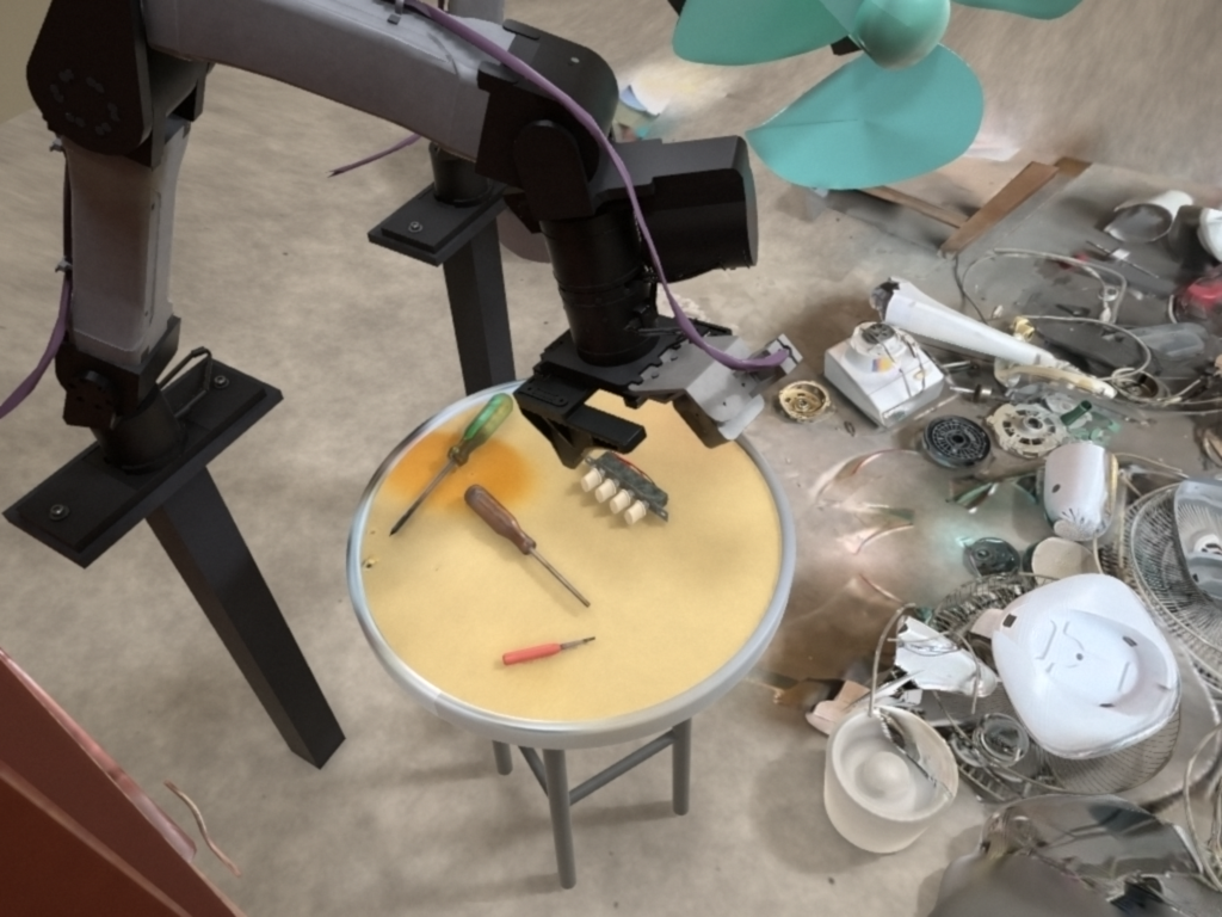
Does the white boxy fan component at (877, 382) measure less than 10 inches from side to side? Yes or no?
Yes.
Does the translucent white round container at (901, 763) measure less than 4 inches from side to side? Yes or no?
No.
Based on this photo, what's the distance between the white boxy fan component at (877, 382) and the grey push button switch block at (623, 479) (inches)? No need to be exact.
Roughly 37 inches.
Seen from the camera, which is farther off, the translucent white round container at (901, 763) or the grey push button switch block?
The translucent white round container.
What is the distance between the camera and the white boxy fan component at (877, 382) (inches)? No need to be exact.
Roughly 63 inches.
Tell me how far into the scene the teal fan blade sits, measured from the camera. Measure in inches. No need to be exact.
Roughly 33 inches.
